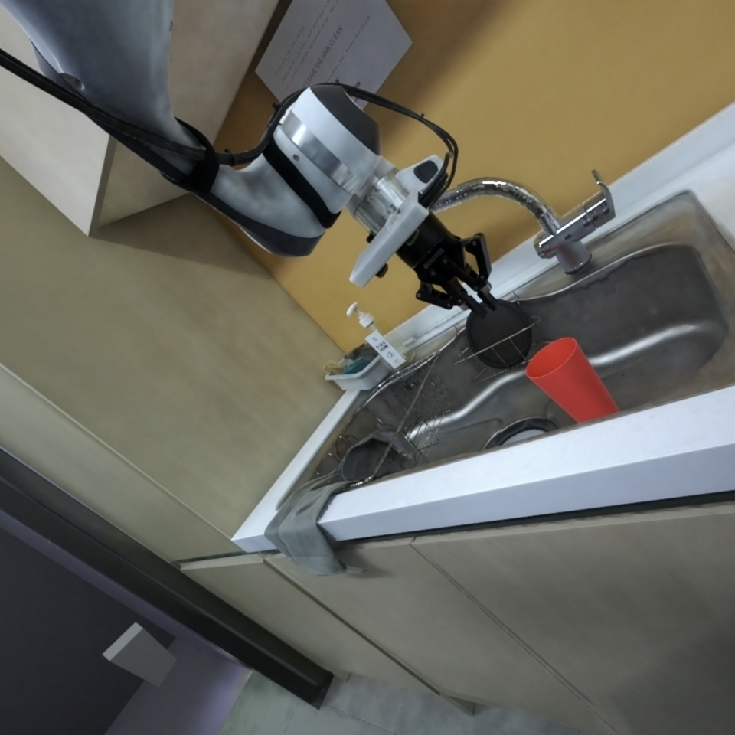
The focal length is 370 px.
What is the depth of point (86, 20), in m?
0.200
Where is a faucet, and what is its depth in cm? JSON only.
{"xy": [555, 242], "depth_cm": 65.3}
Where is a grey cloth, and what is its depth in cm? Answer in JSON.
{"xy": [305, 530], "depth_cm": 58.7}
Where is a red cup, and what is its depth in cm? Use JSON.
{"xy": [570, 364], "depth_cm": 52.5}
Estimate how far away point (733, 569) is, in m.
0.323
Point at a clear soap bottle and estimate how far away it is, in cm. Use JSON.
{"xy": [387, 346], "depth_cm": 94.5}
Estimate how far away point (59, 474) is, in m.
1.019
